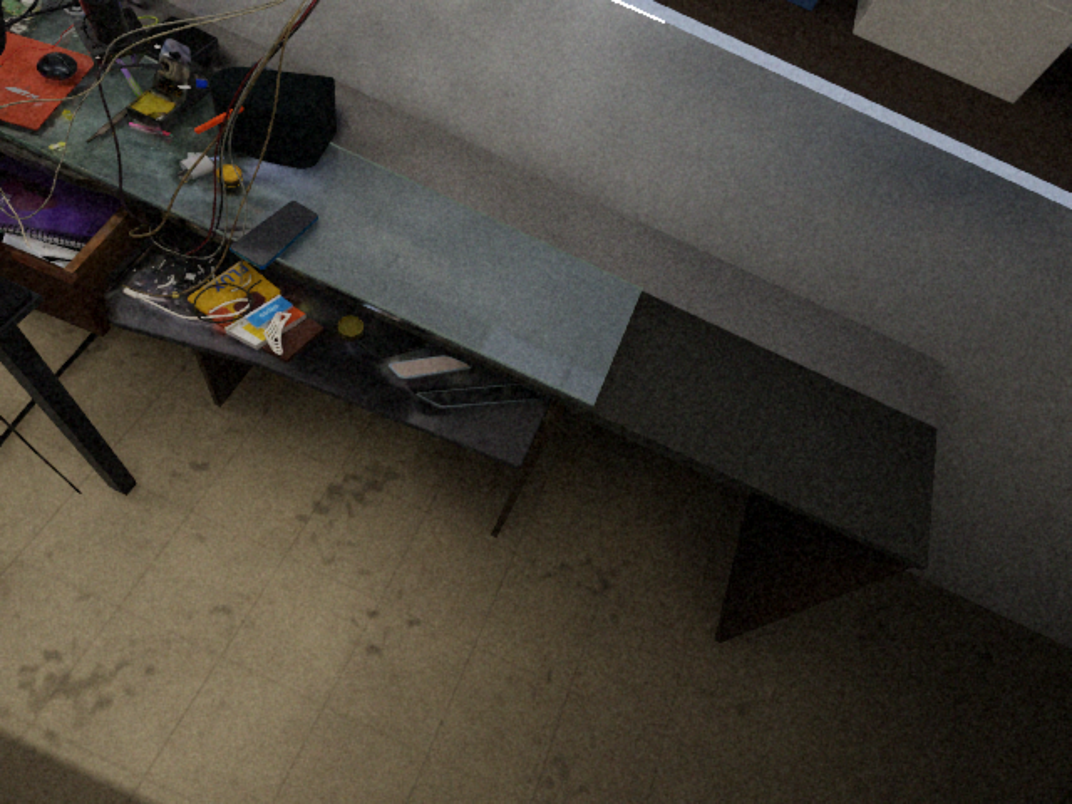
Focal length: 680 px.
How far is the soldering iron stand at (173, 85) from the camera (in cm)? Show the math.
Actual size ≈ 16.1 cm
Edges: (153, 128), (190, 50)
Size in the image = √((190 - 153)² + (128 - 50)²) = 86 px
Distance from the camera = focal length · actual size / size in the image = 680 · 16.1 / 86 = 127.3 cm
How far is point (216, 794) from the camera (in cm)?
145.6
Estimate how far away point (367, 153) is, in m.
1.370
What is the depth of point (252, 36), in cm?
145.1
